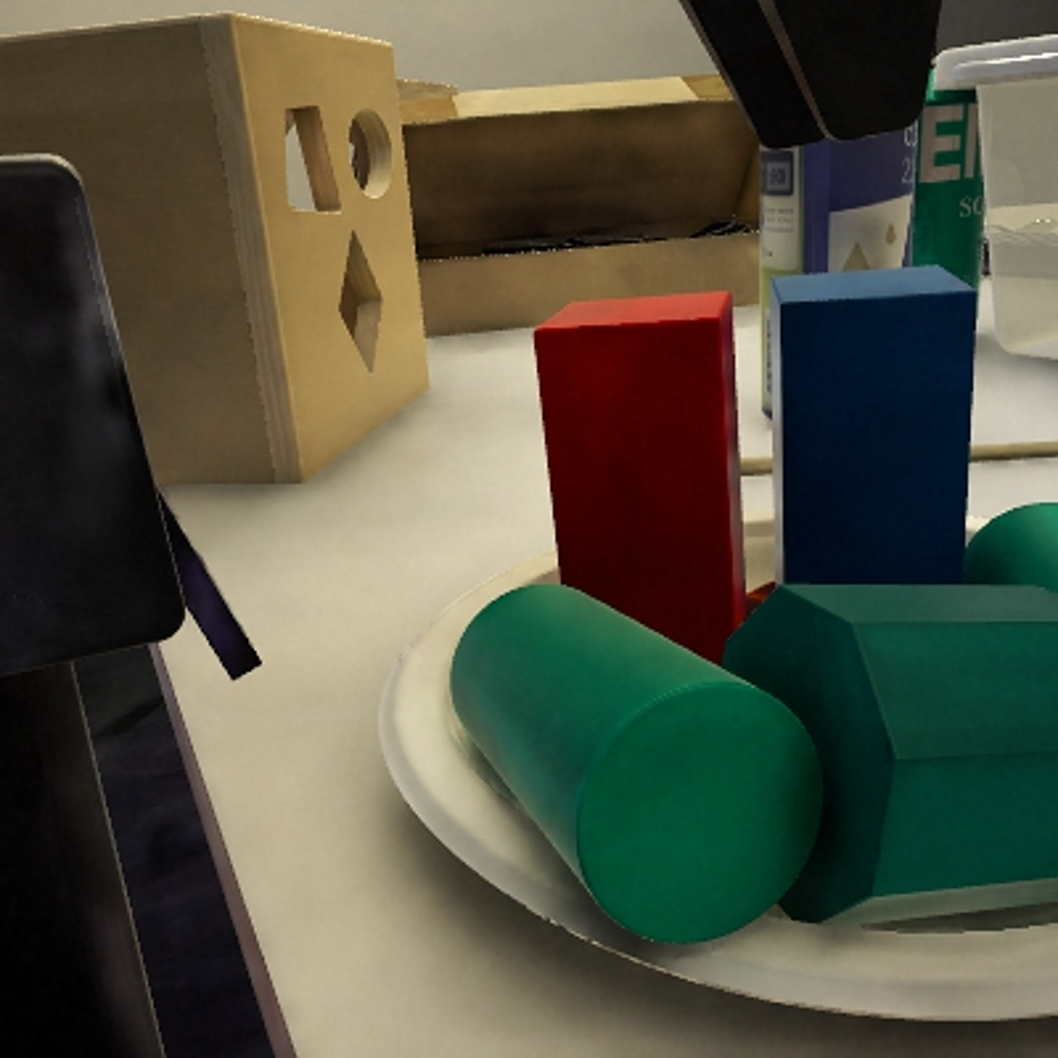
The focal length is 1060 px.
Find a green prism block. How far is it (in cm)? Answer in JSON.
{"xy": [953, 800], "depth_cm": 11.1}
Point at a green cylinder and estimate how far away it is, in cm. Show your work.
Position in the image: (551, 689)
Edges: (539, 825), (735, 675)
Size in pixels = sqrt((735 - 539)**2 + (825 - 675)**2) = 247 px
Real size ~ 2.8 cm
Depth = focal length * real size / size in pixels = 1060 * 2.8 / 247 = 12.0 cm
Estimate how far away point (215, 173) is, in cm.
32.0
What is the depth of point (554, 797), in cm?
11.7
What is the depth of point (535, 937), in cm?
14.4
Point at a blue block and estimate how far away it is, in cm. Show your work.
Position in the image: (882, 458)
Edges: (773, 424), (970, 424)
Size in pixels = 970 - 773 = 197 px
Real size ~ 3.1 cm
Depth = focal length * real size / size in pixels = 1060 * 3.1 / 197 = 16.7 cm
